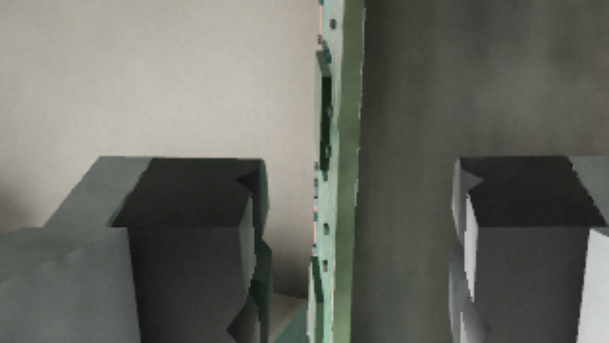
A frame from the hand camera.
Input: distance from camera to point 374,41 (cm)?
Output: 9.6 centimetres.
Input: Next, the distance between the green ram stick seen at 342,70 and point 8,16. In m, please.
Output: 0.062 metres.
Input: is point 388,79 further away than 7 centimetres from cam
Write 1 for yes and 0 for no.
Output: 1
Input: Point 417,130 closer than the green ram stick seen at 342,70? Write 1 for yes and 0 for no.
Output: 0
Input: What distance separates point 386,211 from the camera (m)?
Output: 0.102 metres.
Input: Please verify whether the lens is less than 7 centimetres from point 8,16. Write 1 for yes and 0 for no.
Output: 0
